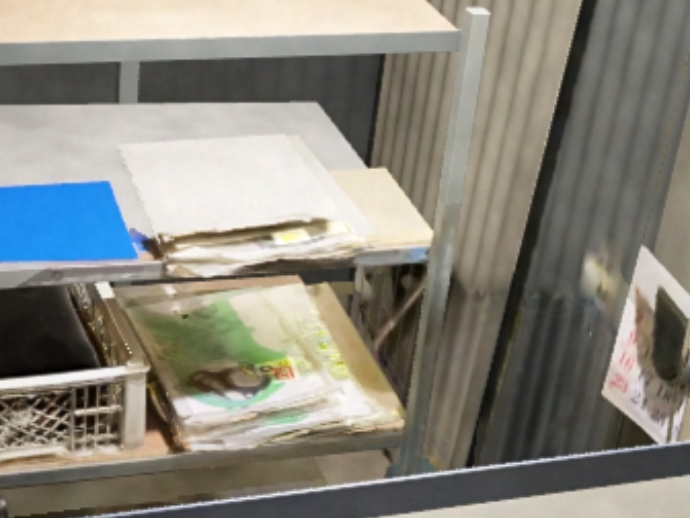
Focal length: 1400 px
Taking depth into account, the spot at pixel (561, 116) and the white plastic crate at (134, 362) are 5 feet apart.
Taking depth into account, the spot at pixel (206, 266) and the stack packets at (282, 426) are 1 foot apart.
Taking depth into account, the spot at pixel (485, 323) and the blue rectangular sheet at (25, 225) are 5 feet apart.
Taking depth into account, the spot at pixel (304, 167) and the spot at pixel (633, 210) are 3 feet apart.
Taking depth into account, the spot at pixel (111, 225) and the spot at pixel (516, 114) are 4 feet apart.
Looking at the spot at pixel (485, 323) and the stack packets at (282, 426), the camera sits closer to the stack packets at (282, 426).
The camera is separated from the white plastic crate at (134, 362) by 7 feet.
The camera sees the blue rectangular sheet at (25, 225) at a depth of 6 feet.
